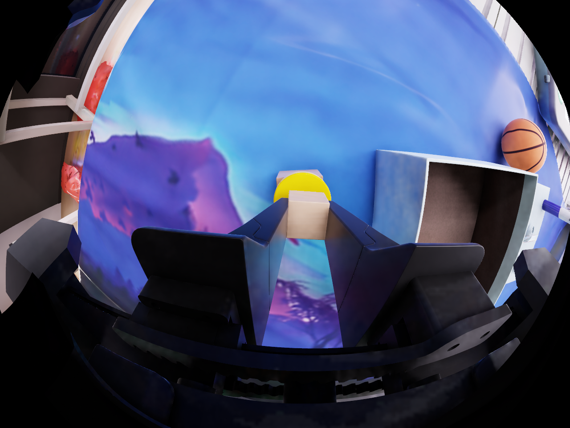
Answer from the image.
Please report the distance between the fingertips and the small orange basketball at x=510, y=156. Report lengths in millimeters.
226 mm

